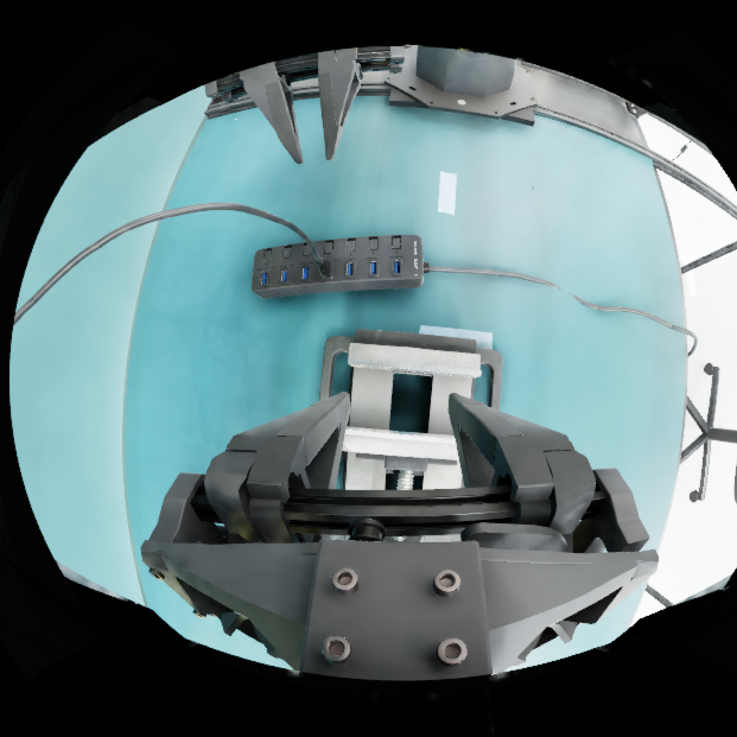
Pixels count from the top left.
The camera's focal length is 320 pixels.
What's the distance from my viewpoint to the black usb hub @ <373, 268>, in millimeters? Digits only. 279
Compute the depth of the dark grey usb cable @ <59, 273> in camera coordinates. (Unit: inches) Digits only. 3.5
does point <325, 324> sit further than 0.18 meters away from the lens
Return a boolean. True
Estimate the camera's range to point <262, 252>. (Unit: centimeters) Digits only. 29.5
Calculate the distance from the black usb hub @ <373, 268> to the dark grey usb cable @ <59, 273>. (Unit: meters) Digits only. 0.238
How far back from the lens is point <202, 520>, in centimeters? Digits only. 8.9
